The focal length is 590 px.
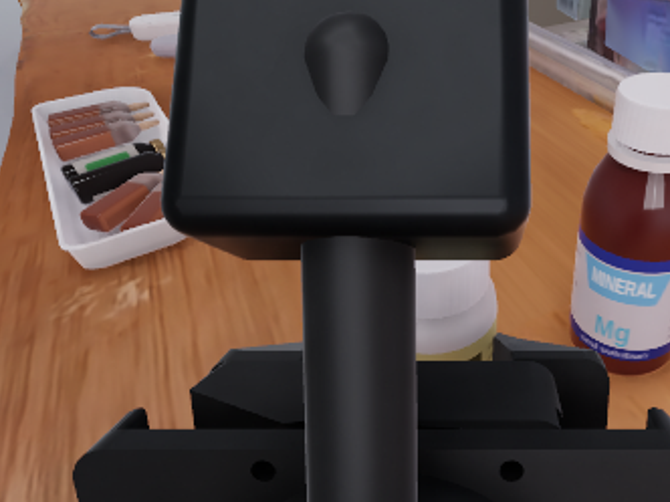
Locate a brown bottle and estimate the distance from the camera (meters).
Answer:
(662,156), 0.163 meters

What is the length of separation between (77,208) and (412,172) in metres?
0.357

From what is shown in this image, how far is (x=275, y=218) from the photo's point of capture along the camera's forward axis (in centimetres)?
6.7

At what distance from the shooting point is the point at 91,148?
43.6 centimetres

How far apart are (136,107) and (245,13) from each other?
1.413 feet

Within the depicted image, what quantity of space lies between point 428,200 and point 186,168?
0.088ft

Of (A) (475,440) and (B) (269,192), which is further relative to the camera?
(A) (475,440)

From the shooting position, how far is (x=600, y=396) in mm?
112

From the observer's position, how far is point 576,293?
0.693ft

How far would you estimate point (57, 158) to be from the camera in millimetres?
441

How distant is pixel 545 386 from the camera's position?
0.342ft

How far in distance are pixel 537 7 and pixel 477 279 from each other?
1.488 feet

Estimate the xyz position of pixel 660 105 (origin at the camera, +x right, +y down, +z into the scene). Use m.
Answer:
(0.094, -0.043, 0.153)

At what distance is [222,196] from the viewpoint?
0.224ft

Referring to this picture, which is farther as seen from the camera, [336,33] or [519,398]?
[519,398]

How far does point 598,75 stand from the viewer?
0.397m

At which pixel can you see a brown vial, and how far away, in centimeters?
[85, 144], 43.4 centimeters

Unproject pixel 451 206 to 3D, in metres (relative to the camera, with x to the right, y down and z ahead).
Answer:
(0.013, -0.005, 0.062)

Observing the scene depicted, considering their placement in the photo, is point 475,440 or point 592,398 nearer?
point 475,440
